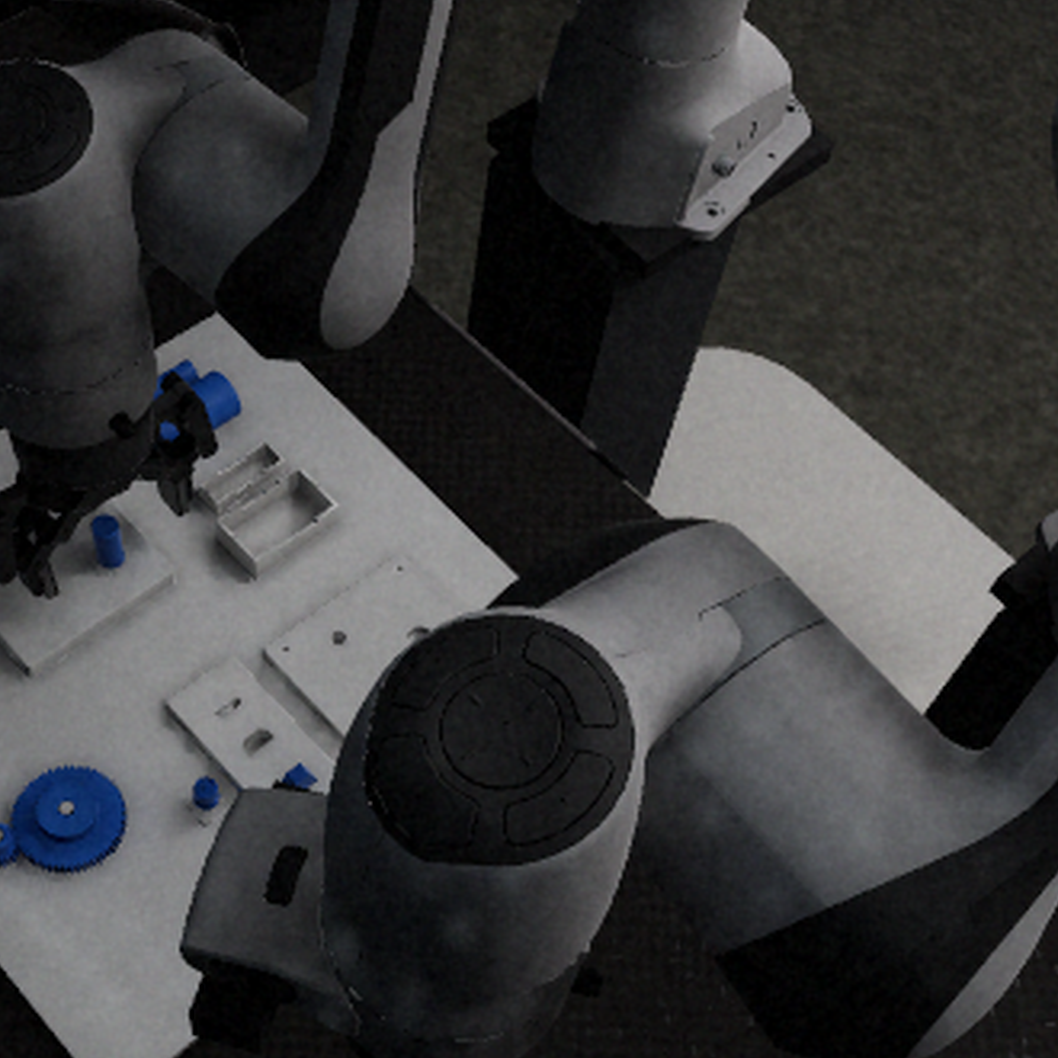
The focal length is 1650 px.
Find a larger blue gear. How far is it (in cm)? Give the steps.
Position in the image: (30, 815)
Edge pixels: (19, 837), (124, 802)
Apparent size = √((124 - 19)² + (837 - 802)²) = 111 px
Physical size ≈ 5.9 cm
Depth = focal length × physical size / apparent size = 1650 × 5.9 / 111 = 87.7 cm
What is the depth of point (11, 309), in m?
0.725
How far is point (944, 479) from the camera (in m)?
2.137
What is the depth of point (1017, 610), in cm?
107.5
